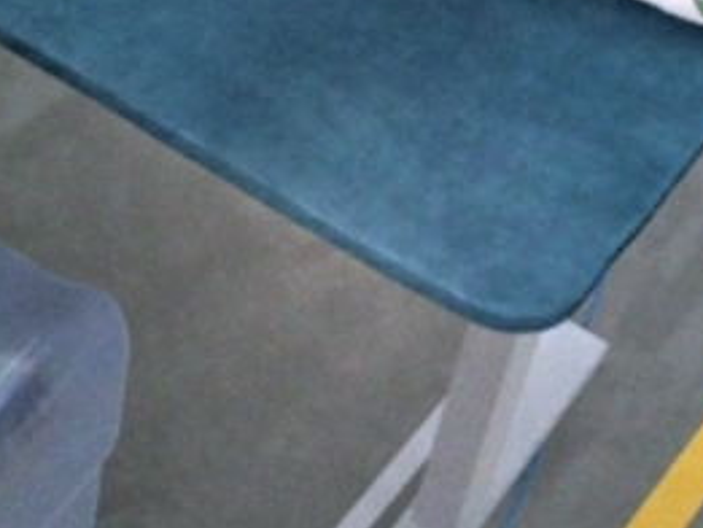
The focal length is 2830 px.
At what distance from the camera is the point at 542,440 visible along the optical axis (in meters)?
3.028

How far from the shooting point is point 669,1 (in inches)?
89.08

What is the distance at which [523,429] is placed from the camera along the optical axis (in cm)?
301.0

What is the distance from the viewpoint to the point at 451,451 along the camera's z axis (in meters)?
2.800

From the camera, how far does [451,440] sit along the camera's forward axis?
2.788 m

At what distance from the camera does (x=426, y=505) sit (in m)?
2.885

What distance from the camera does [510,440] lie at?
2.999 metres

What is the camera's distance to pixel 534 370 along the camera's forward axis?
3.059 m
